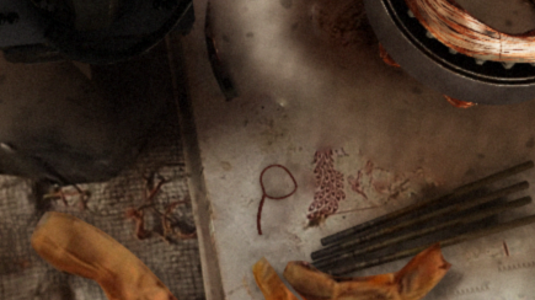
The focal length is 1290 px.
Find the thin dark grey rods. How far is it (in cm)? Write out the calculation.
Location: (447, 225)
Opposite edges: (313, 266), (531, 199)
Size in the image = √((531 - 313)² + (266 - 199)²) = 228 px
Actual size ≈ 12.3 cm
Distance from the camera = focal length · actual size / size in the image = 1290 · 12.3 / 228 = 69.6 cm
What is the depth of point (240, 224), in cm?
67.2
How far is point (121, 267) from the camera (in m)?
0.670
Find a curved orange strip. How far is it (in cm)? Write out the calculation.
Location: (129, 283)
Opposite edges: (102, 288), (129, 250)
Size in the image = √((129 - 102)² + (288 - 250)²) = 47 px
Actual size ≈ 2.4 cm
Distance from the camera = focal length · actual size / size in the image = 1290 · 2.4 / 47 = 65.9 cm
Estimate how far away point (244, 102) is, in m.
0.699
